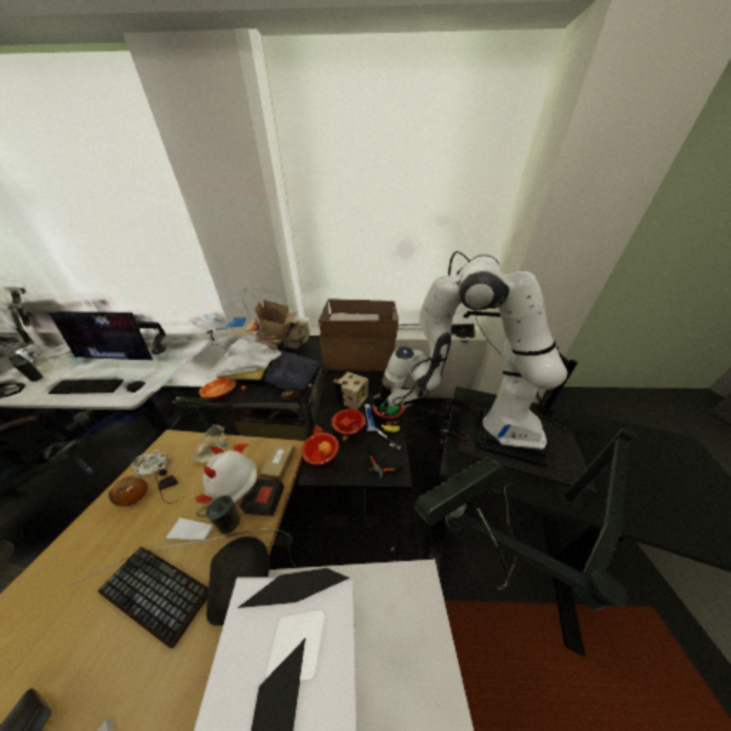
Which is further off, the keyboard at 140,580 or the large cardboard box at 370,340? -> the large cardboard box
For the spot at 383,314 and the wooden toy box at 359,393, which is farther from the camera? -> the spot at 383,314
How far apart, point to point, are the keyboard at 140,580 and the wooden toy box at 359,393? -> 1.06 metres
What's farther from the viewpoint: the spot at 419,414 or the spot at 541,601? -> the spot at 419,414
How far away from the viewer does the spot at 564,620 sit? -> 1.17 metres
